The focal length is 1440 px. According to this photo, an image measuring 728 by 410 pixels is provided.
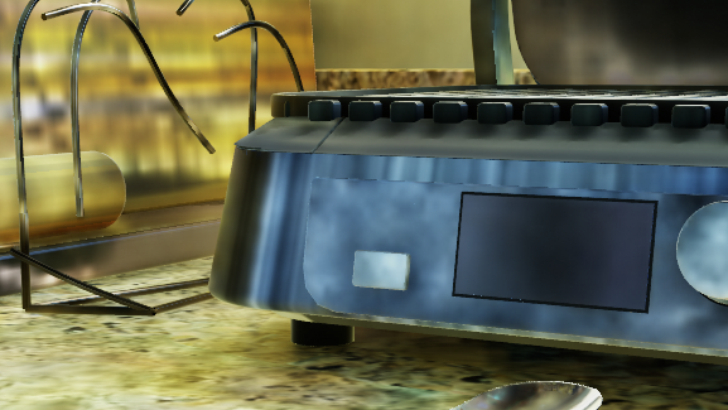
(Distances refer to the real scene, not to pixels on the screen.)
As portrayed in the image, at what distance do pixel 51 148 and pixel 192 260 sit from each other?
9.2 cm

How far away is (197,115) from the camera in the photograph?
0.833 metres

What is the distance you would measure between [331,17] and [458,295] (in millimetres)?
529

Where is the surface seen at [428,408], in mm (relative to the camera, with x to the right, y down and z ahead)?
(20, 62, 435)

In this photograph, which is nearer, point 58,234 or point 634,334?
point 634,334

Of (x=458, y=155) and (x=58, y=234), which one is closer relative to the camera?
(x=458, y=155)

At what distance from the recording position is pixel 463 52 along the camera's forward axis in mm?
906

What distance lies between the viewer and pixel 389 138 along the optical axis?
0.482 meters

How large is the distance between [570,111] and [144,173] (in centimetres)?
37.8

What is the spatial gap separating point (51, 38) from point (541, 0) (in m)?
0.250

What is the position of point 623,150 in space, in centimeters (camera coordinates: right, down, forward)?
(7.9, -1.6, 43.8)

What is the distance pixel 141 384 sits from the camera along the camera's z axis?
469mm

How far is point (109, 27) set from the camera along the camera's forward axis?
772 millimetres

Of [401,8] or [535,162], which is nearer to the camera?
[535,162]

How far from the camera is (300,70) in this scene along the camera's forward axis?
924 mm

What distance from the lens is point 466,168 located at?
457mm

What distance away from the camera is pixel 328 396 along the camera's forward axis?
0.450 metres
